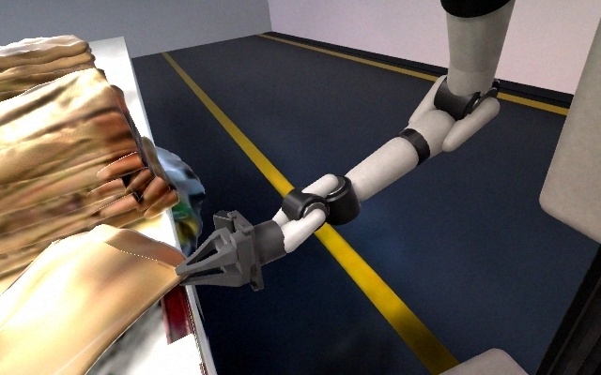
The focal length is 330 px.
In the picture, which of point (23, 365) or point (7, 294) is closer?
point (23, 365)

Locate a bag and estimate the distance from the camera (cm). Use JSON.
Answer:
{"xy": [151, 190], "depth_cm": 59.9}

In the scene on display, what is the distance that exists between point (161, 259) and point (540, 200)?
0.510 meters

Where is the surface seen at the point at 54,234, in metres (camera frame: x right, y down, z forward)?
(-0.400, 0.077, 0.539)

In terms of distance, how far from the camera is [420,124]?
1.803 ft

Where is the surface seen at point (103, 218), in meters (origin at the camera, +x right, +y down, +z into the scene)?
(-0.342, 0.055, 0.577)

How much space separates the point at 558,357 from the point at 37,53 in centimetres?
157.1

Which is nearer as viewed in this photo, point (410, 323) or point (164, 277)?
point (164, 277)

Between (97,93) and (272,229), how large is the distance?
0.457 m

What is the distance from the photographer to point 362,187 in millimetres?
515

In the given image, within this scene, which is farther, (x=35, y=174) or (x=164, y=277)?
(x=35, y=174)

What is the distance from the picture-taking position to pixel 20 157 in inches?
20.17

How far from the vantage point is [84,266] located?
0.439 m

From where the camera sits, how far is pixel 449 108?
54.8 centimetres

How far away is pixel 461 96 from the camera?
52.5 cm

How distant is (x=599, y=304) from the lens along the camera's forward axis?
52.2 centimetres

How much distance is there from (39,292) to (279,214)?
0.319 m

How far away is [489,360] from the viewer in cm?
98.5
